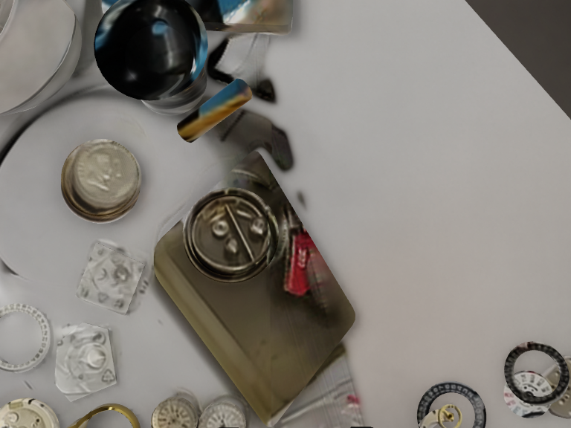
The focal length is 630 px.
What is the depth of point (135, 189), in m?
0.233
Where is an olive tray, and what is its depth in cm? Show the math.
Pixel: (253, 258)
Edge pixels: (197, 200), (319, 367)
Size in the image = √((319 - 197)² + (367 - 200)²) = 207 px
Real size ≈ 7.6 cm
Distance = focal length × real size / size in the image = 630 × 7.6 / 207 = 23.1 cm
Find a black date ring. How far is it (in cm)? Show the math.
Pixel: (535, 347)
Edge pixels: (536, 341), (536, 405)
Size in the image = 405 - 341 = 64 px
Real size ≈ 2.3 cm
Distance = focal length × real size / size in the image = 630 × 2.3 / 64 = 22.6 cm
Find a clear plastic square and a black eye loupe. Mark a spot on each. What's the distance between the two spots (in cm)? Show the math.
Clear plastic square: at (117, 283), depth ≈ 23.7 cm
Black eye loupe: at (146, 58), depth ≈ 21.8 cm
Difference across the image ≈ 8.2 cm
Depth difference = 23.7 - 21.8 = 1.9 cm
Distance = √(difference across the image² + depth difference²) = √(8.2² + 1.9²) = 8.4 cm
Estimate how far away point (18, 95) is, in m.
0.198
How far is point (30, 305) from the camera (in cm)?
23.6
